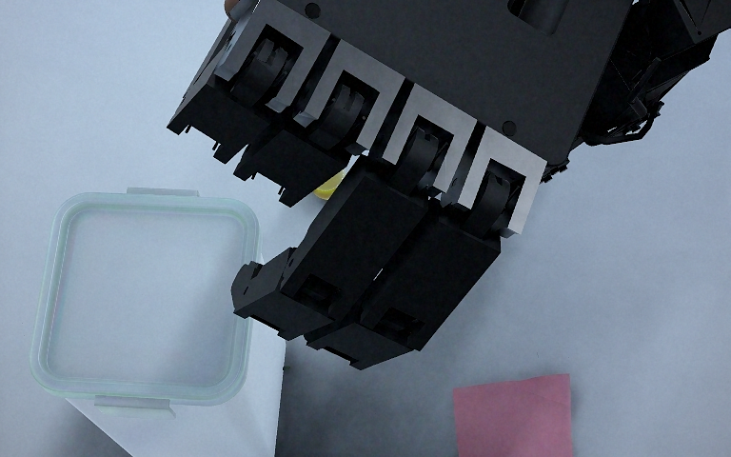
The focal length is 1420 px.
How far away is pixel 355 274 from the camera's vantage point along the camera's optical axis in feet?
1.61

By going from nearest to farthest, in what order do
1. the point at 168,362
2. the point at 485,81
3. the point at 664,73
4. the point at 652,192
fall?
1. the point at 485,81
2. the point at 664,73
3. the point at 168,362
4. the point at 652,192

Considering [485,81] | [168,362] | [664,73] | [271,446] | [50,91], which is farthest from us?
[50,91]

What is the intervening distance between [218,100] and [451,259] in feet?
0.31

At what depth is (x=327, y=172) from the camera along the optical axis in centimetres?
48.5

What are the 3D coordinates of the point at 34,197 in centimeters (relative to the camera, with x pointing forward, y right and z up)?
(88.0, -20.5, 1.9)

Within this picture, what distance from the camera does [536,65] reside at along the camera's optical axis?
0.49m

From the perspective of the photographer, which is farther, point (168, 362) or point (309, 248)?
point (168, 362)

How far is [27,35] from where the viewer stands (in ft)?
3.04

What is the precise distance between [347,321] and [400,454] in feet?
0.98

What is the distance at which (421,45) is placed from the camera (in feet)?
1.55

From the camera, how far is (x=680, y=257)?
0.83 metres

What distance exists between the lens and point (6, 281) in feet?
2.82

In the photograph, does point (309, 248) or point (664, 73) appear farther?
point (664, 73)

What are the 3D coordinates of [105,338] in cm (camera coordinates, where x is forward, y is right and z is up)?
(65.2, -12.0, -5.0)

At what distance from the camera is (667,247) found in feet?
2.75

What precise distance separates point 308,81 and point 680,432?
1.345 feet

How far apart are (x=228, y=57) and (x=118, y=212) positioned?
0.25 meters

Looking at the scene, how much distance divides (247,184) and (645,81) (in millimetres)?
398

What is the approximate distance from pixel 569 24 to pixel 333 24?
8.7 centimetres

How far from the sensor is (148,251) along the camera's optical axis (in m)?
0.67

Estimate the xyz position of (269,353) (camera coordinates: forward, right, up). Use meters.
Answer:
(0.754, -0.051, -0.067)

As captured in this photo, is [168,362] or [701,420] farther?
[701,420]
